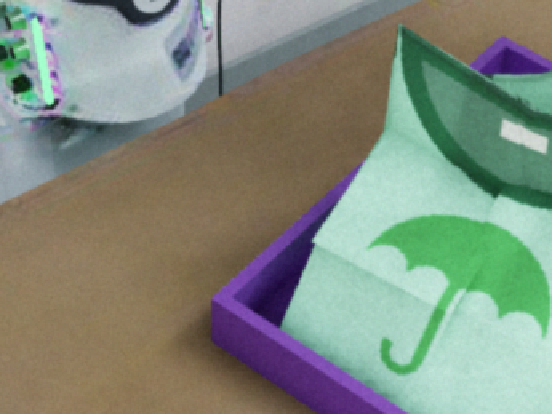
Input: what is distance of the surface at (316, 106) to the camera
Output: About 95.2 cm
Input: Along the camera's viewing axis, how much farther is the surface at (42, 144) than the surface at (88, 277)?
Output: About 30.8 cm
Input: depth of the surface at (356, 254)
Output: About 75.8 cm
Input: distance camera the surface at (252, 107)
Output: About 94.9 cm
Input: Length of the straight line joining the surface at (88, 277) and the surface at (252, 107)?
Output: About 17.7 cm
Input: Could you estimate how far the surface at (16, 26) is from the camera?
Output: About 107.0 cm
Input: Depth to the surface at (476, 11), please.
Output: About 102.7 cm
